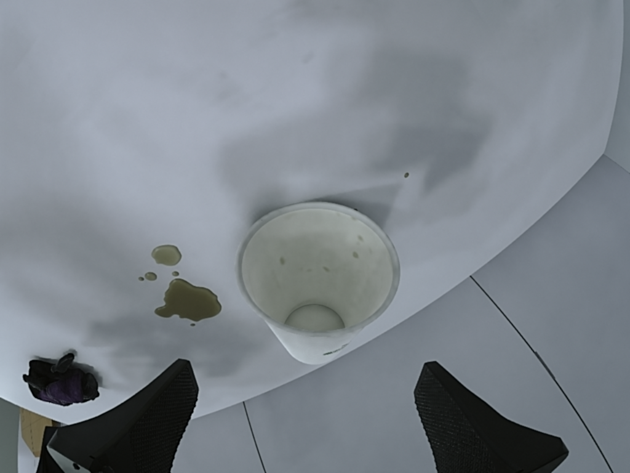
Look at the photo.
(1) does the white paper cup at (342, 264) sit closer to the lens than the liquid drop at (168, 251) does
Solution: no
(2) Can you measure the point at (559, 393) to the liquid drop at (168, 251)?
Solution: approx. 0.435 m
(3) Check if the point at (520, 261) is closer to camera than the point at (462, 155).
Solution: no
